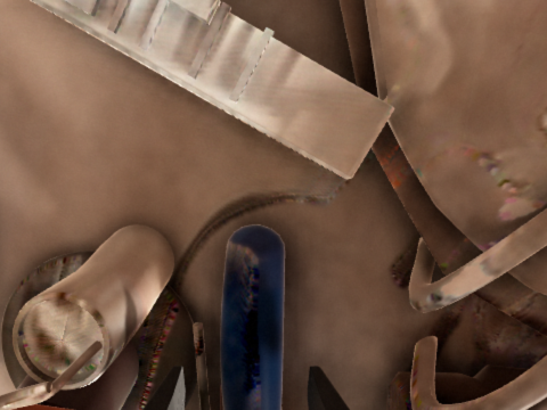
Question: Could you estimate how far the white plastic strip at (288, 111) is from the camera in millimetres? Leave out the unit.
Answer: 99

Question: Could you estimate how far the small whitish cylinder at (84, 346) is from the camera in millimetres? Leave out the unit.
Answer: 102

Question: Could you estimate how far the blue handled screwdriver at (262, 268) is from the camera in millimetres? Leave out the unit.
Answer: 129

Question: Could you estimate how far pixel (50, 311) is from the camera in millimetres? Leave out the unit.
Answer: 101

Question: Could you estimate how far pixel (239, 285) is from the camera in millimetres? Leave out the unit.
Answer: 129

